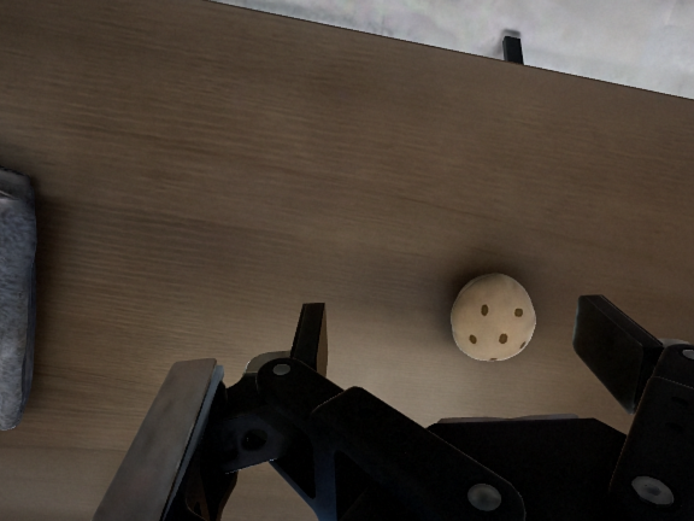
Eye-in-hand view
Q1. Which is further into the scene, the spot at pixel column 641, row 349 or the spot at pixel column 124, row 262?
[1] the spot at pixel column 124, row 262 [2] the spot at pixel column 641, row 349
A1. [1]

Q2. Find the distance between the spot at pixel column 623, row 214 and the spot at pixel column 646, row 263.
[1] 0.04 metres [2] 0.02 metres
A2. [1]

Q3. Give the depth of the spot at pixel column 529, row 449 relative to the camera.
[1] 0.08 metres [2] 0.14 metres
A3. [1]

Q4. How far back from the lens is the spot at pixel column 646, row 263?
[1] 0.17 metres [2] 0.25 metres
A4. [2]

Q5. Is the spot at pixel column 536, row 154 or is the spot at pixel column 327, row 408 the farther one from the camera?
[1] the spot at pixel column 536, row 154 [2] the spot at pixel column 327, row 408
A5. [1]

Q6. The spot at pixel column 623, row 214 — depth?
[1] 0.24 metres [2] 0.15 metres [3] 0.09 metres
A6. [1]

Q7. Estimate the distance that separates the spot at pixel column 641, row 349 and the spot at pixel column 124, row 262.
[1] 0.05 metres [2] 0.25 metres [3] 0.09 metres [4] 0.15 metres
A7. [2]

